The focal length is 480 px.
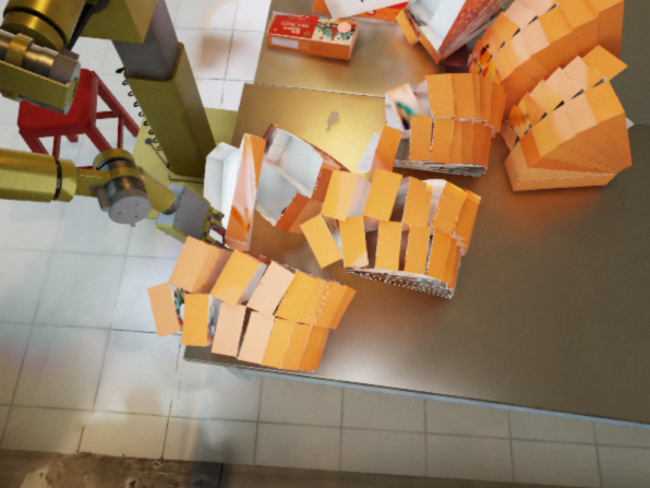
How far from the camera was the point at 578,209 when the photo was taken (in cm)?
128.1

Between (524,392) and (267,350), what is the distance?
0.617 meters

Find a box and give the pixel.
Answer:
(231, 183)

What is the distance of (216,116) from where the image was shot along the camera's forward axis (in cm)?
189.1

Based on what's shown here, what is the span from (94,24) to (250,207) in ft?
1.681

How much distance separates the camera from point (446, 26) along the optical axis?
1.359m

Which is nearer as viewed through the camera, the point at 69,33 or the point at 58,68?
the point at 58,68

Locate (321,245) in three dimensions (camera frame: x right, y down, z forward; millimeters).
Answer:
(-8, 3, 895)

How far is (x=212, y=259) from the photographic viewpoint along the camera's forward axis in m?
0.860

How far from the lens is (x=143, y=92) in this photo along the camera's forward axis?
4.423 ft

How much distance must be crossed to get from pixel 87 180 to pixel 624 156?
1183mm

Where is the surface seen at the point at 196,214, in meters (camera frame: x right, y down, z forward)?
(-0.250, -0.056, 0.929)

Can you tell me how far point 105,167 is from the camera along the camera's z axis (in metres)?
0.714

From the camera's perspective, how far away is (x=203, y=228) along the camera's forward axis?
0.952m

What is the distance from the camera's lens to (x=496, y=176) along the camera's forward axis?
1.311 m

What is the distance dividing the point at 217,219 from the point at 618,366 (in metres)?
0.975

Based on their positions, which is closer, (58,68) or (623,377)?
(58,68)

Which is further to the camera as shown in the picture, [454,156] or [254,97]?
[254,97]
